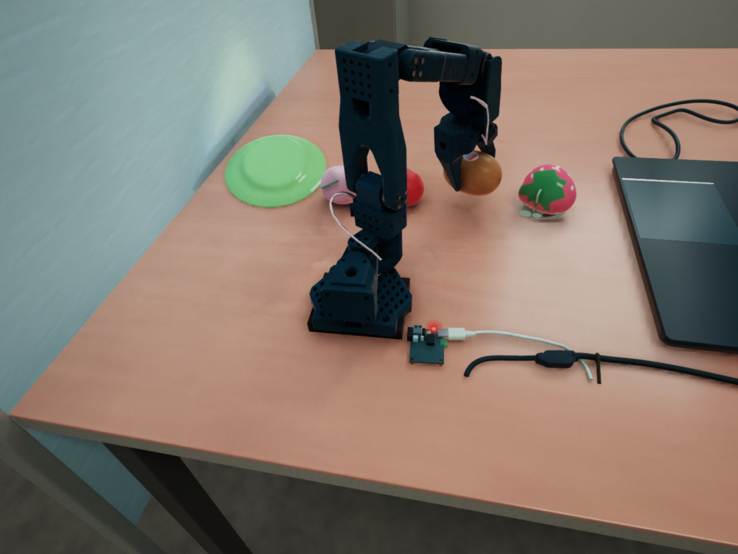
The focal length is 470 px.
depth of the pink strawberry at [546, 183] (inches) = 23
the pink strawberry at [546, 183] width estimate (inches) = 3
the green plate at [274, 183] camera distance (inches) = 27
